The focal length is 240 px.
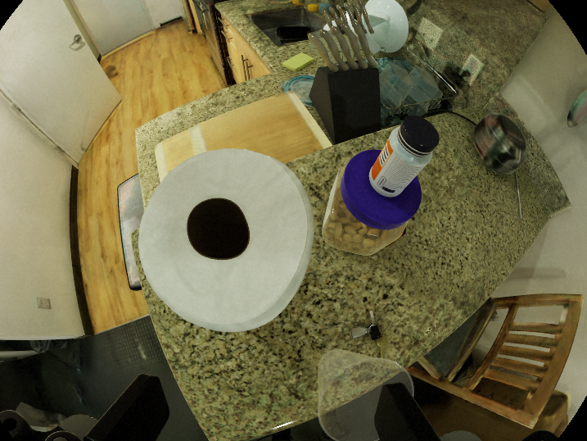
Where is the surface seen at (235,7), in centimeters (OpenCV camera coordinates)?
(-34.9, -133.8, 104.4)

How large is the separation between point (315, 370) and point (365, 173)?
0.338 m

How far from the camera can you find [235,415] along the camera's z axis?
327 millimetres

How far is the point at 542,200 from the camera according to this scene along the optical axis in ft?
1.677

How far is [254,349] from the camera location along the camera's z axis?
0.376 meters

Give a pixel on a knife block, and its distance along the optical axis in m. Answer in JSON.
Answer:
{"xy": [358, 85], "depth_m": 0.554}

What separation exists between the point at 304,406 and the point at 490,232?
0.587 metres

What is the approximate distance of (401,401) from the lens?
0.167 ft

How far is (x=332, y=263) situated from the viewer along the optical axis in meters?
0.433

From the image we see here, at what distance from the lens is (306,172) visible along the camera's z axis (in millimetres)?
496

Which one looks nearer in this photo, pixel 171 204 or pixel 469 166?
pixel 171 204

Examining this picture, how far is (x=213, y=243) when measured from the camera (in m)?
0.234

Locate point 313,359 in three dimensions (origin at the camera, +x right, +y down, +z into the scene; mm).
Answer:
(37, 246, 373)

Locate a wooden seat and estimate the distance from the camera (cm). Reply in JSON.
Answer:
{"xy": [447, 357], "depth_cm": 65.1}

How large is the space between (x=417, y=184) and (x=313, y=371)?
35.3 cm

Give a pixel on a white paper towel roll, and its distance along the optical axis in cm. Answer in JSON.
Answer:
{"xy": [250, 234], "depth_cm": 15.8}

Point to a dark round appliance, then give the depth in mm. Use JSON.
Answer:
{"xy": [505, 143], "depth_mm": 438}

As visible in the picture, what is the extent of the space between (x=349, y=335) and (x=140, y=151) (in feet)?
2.590

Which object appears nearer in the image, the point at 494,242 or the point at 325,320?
the point at 325,320

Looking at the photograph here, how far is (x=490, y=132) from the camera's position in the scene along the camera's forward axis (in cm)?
46.5

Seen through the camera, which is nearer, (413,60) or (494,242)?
(494,242)
